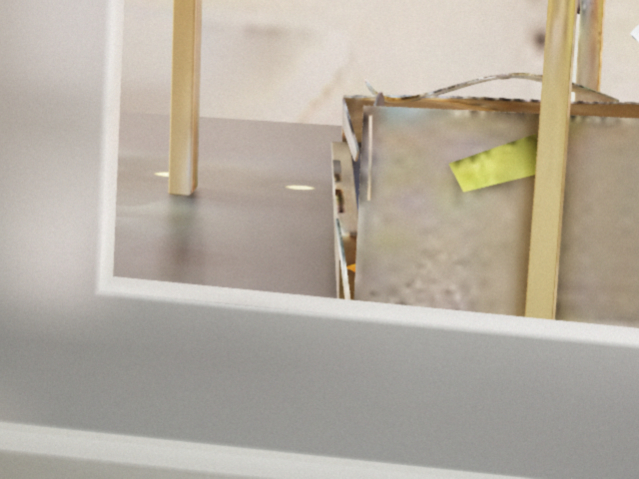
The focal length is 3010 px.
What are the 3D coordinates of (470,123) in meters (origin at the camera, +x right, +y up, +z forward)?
(0.129, 0.099, 2.568)

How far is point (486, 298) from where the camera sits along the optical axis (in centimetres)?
259.2

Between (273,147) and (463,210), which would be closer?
(463,210)

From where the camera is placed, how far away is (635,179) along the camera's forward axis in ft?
8.46

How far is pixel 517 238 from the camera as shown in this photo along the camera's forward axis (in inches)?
101.77

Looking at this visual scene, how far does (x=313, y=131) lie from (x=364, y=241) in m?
0.90

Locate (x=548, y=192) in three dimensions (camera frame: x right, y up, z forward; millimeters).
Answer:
(193, 40, 2529)

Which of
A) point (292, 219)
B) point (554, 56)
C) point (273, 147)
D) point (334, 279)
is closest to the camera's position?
point (554, 56)

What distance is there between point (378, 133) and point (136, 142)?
84.1 centimetres

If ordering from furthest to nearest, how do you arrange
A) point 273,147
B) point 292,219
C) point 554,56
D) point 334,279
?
point 273,147 → point 292,219 → point 334,279 → point 554,56

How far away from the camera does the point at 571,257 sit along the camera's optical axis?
101.92 inches

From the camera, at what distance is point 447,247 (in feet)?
8.48

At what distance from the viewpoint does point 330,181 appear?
3.22 meters

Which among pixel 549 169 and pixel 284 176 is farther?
pixel 284 176

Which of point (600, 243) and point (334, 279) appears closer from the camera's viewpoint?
point (600, 243)

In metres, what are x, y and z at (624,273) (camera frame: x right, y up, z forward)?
(0.263, -0.030, 2.592)

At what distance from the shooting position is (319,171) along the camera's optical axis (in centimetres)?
326.9

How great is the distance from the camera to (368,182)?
8.432 feet

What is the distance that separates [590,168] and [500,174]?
7.7 cm

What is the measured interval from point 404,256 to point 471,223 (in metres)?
0.06

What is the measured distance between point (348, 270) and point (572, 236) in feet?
0.69

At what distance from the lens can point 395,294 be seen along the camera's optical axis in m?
2.59

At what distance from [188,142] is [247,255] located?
0.824ft
